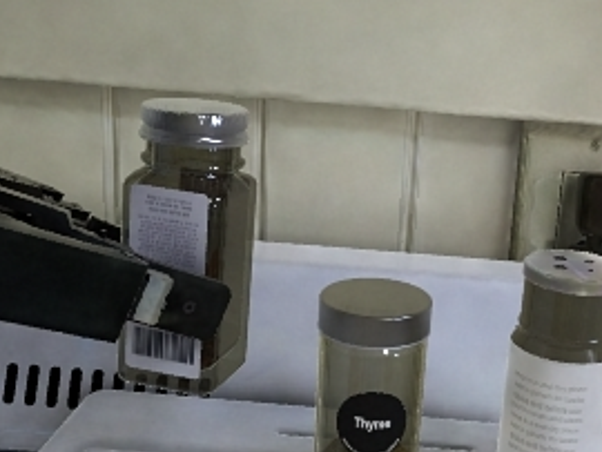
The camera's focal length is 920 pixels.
**Question:** What's the z-distance of the point at [585, 74] from the camera?
[1] 150 mm
[2] 469 mm
[3] 85 mm
[4] 265 mm
**Answer:** [2]

**Question:** Determine the distance from the point at [353, 268] to the point at [513, 110].
[1] 73 mm
[2] 44 mm
[3] 27 mm
[4] 119 mm
**Answer:** [4]

**Question:** nearer the camera? the point at [119, 192] or the point at [600, 375]
[1] the point at [600, 375]
[2] the point at [119, 192]
**Answer:** [1]

**Question:** Roughly how far is the point at [119, 192] from the point at [473, 234] in the actual scene?
[1] 100 mm
[2] 202 mm
**Answer:** [2]

**Question:** What's the distance from my viewpoint to the point at [473, 234]?
[1] 523 mm
[2] 260 mm
[3] 1053 mm
[4] 129 mm
**Answer:** [1]

